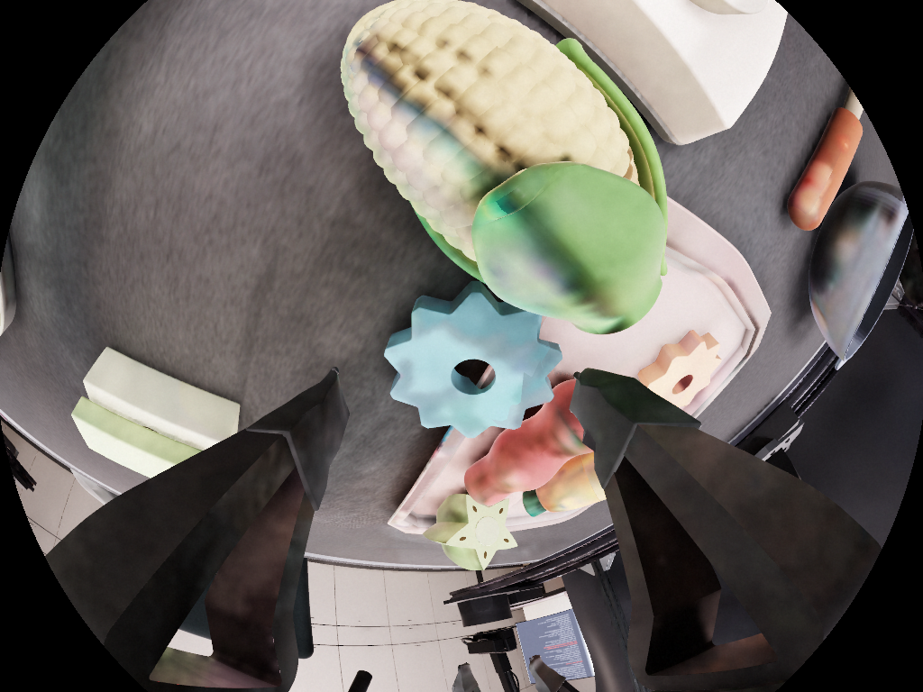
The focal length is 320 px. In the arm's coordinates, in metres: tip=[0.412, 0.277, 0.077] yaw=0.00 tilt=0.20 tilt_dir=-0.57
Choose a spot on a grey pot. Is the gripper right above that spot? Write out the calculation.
Grey pot: at (823, 304)
Spot straight below the gripper: (451, 352)
Error right in the picture: about 0.210 m
Error up in the picture: about 0.013 m
Picture right, in the arm's axes = (cos(yaw), sin(yaw)) = (cos(0.00), sin(0.00)) = (1.000, 0.000)
Picture up, in the arm's axes = (-sin(yaw), cos(yaw)) = (0.000, 1.000)
Move = error right * picture right + error up * picture up = 0.210 * (1.000, 0.000) + 0.013 * (0.000, 1.000) = (0.210, 0.013) m
New position = tip + move = (0.412, 0.277) + (0.210, 0.013) = (0.622, 0.290) m
Distance to move = sqrt(0.210^2 + 0.013^2) = 0.210 m
Lined up (within 0.02 m)? 0.210 >= 0.02, so no
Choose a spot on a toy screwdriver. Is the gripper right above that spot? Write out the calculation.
Toy screwdriver: at (795, 207)
Spot straight below the gripper: (451, 352)
Error right in the picture: about 0.150 m
Error up in the picture: about 0.055 m
Picture right, in the arm's axes = (cos(yaw), sin(yaw)) = (cos(0.00), sin(0.00)) = (1.000, 0.000)
Picture up, in the arm's axes = (-sin(yaw), cos(yaw)) = (0.000, 1.000)
Move = error right * picture right + error up * picture up = 0.150 * (1.000, 0.000) + 0.055 * (0.000, 1.000) = (0.150, 0.055) m
New position = tip + move = (0.412, 0.277) + (0.150, 0.055) = (0.562, 0.332) m
Distance to move = sqrt(0.150^2 + 0.055^2) = 0.160 m
Lined up (within 0.02 m)? 0.160 >= 0.02, so no
